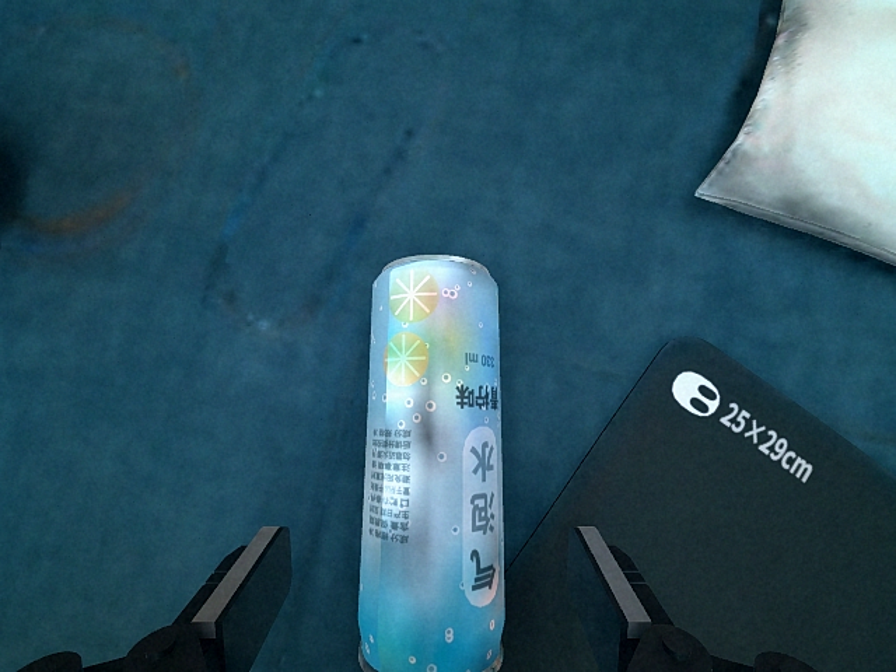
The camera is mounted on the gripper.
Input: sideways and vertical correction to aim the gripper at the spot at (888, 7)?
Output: right 0.208m, then up 0.207m
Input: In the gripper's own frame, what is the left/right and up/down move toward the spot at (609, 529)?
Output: right 0.079m, then down 0.030m
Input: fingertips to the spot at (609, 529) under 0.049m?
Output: no
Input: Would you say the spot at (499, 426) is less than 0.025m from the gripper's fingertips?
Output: no
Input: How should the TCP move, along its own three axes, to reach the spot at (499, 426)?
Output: right 0.026m, then up 0.026m, then forward 0.033m
